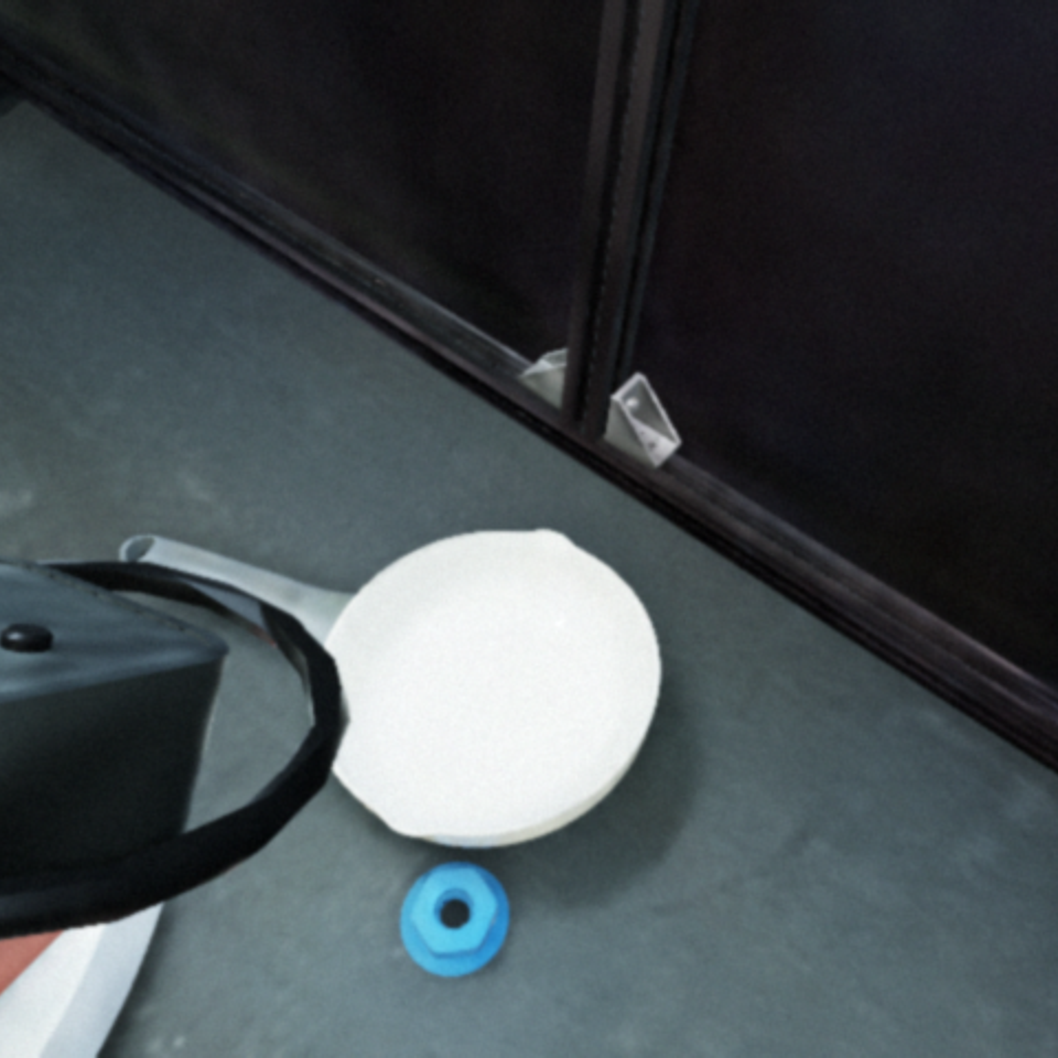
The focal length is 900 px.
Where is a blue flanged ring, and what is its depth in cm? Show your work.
Pixel: (422, 904)
Edge pixels: (401, 919), (509, 919)
Span in pixels = 509 - 401 = 108 px
Actual span ≈ 3.4 cm
Depth = focal length * actual span / span in pixels = 900 * 3.4 / 108 = 28.3 cm
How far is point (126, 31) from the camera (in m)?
0.450
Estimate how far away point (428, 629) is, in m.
0.348
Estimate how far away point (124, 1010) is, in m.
0.267
